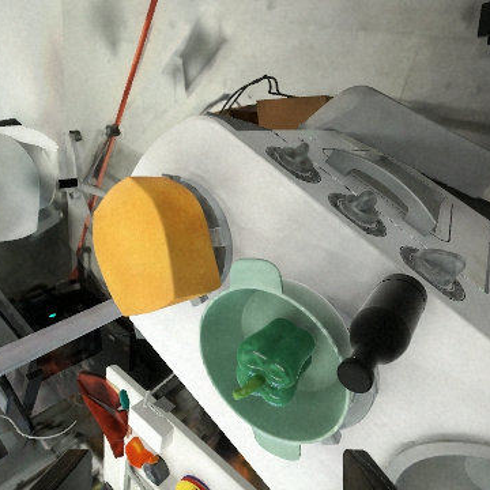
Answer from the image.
Query: Which way is the black bottle at pixel [380, 317] from the fingertips, left or right, and how far? [cm] No need to be exact. Format: JSON Positive means right.
Result: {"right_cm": 9}
Query: Can you tell me the distance from the gripper's fingers to the yellow sponge at pixel [172, 249]? [cm] No need to be exact. Format: JSON
Result: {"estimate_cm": 19}
Query: If the end effector travels 30 cm straight along where it's pointed, does it stop short of the oven knob at pixel [357, 206]? Format: JSON
Result: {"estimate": false}
Query: Along the approach vector, what's the offset from the TCP to point [323, 357]? [cm] No need to be exact. Format: JSON
Result: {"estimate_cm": 15}
Query: Work out how far the gripper fingertips are from the green bell pepper at pixel [266, 362]. [cm] No need to be exact. Format: JSON
Result: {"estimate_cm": 12}
Query: Does point [296, 324] lie closer than 7.4 cm to the tips of the claw? Format: JSON
Result: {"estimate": false}
Query: In which lateral direction, left or right, does the oven knob at pixel [357, 206] sit relative to the gripper? Format: JSON
Result: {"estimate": "right"}
